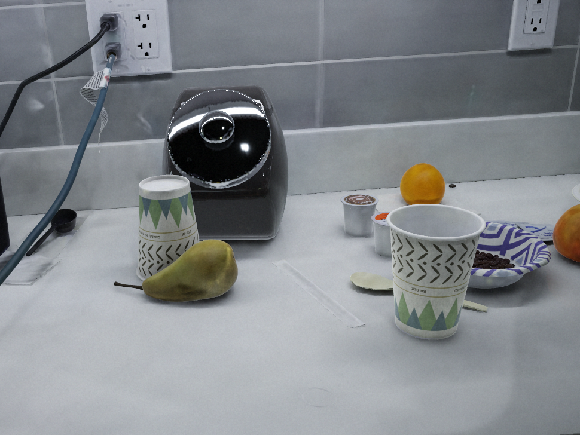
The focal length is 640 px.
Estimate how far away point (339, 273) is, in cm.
76.8
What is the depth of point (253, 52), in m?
0.958
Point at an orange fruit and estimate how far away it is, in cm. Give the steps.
Pixel: (413, 190)
Endpoints: (400, 184), (444, 183)
Span in the image = sqrt((444 - 400)^2 + (184 - 183)^2) = 44 px
Physical span: about 6.2 cm
Depth = focal length * physical span / span in the image = 640 * 6.2 / 44 = 90.2 cm
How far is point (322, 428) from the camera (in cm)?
51.8
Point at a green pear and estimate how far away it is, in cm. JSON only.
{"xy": [203, 259], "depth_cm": 70.3}
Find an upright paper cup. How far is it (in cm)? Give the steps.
Pixel: (429, 299)
Endpoints: (404, 333), (441, 204)
Span in the image = sqrt((441 - 404)^2 + (333 - 204)^2) = 134 px
Physical span: about 13.4 cm
Depth = focal length * physical span / span in the image = 640 * 13.4 / 134 = 64.0 cm
